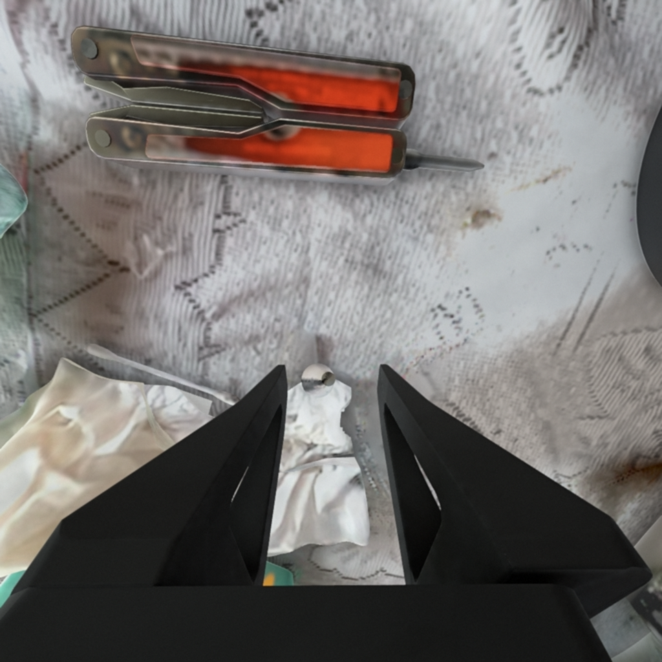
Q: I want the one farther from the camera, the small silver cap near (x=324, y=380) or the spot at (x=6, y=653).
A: The small silver cap near (x=324, y=380)
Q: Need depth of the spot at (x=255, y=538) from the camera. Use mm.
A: 83 millimetres
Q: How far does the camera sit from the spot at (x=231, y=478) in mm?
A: 57 millimetres
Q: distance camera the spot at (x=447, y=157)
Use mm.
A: 103 millimetres
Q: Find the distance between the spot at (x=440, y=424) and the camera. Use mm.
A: 67 millimetres
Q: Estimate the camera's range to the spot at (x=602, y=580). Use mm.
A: 39 millimetres
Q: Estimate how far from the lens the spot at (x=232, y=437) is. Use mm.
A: 62 millimetres
